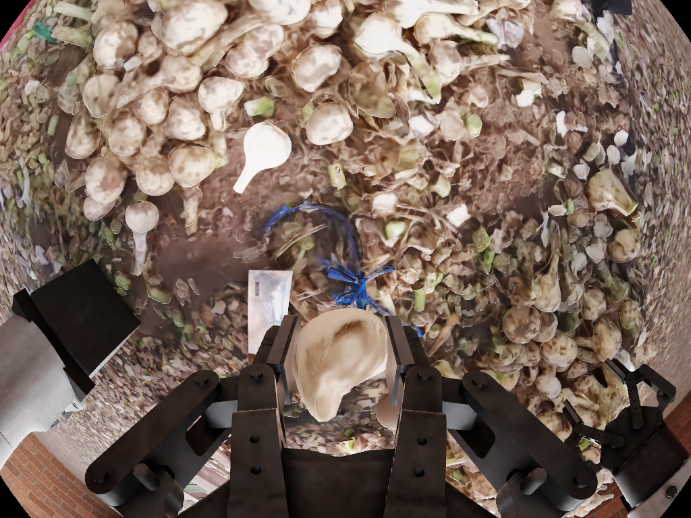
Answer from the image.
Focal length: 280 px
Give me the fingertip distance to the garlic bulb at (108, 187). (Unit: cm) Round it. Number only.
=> 32
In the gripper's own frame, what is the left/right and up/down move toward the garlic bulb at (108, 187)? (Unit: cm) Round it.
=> left 27, then up 8
